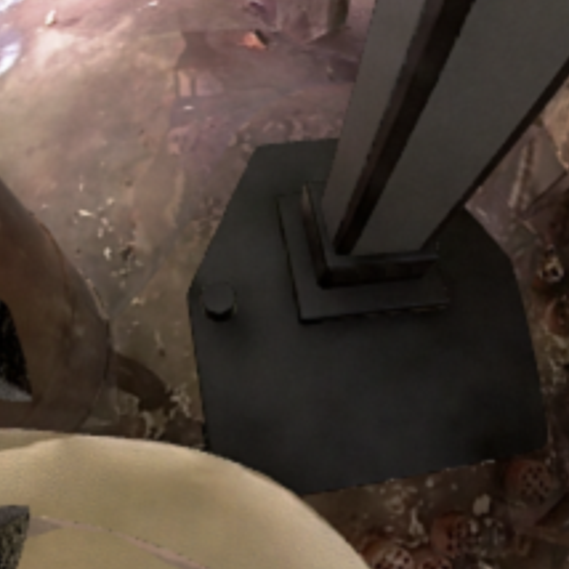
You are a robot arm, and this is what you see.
At what distance from the camera does the spot at [97, 469] appear, in millimeters? Reply in plain English. From the viewpoint of this photo, the spot at [97, 469] is 206 mm away.
I need to know which of the spot at [232, 381] and the spot at [323, 535] is farther from the camera. Reply in plain English. Between the spot at [232, 381] and the spot at [323, 535], the object deeper in the scene is the spot at [232, 381].
the camera and the spot at [402, 378] less than 1000 mm apart? yes
Compare the depth of the spot at [333, 14] and the spot at [320, 237]. Which is farther? Reply in plain English. Comparing the spot at [333, 14] with the spot at [320, 237], the object at greater depth is the spot at [333, 14].
What is the distance between the camera and the spot at [405, 400], in millimeters? Reply in plain English. Looking through the camera, the spot at [405, 400] is about 732 mm away.
